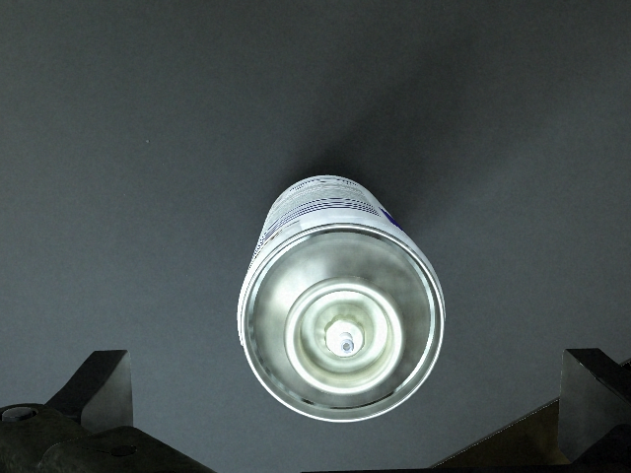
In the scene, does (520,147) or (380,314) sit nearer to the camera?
(380,314)

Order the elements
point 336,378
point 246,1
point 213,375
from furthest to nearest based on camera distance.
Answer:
point 213,375
point 246,1
point 336,378

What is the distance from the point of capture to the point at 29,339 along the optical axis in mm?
399

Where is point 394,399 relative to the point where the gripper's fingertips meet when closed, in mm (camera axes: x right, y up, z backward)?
(16, -16, -58)

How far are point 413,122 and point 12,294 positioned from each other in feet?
0.693

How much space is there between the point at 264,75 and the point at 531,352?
188 millimetres

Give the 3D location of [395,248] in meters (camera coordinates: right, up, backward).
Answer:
(0.023, -0.003, -0.231)

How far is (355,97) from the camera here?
384mm

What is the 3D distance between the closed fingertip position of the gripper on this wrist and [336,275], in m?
0.046

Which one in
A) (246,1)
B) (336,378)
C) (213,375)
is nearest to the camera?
(336,378)

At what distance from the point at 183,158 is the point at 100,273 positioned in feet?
0.229

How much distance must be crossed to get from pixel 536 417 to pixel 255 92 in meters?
0.784

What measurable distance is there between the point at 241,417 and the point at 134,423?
0.053m

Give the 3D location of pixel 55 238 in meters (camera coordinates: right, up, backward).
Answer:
(-0.125, -0.001, -0.392)

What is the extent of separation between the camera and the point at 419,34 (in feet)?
1.249

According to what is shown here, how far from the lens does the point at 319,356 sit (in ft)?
0.731

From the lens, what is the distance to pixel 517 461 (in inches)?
37.72

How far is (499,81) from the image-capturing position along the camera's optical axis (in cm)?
38.4

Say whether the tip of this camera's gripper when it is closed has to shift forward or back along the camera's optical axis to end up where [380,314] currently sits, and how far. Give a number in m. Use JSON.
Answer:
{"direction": "forward", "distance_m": 0.045}

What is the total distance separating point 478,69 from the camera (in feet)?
1.258

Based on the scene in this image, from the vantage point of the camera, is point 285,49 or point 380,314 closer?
point 380,314

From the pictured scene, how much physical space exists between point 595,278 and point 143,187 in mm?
223

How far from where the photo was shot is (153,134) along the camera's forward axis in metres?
0.386

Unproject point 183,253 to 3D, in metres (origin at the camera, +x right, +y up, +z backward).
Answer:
(-0.064, -0.008, -0.394)

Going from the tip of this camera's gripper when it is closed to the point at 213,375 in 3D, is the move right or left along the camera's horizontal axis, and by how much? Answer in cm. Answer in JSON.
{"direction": "left", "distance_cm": 5.7}

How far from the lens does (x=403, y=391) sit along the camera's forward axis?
23.4 cm
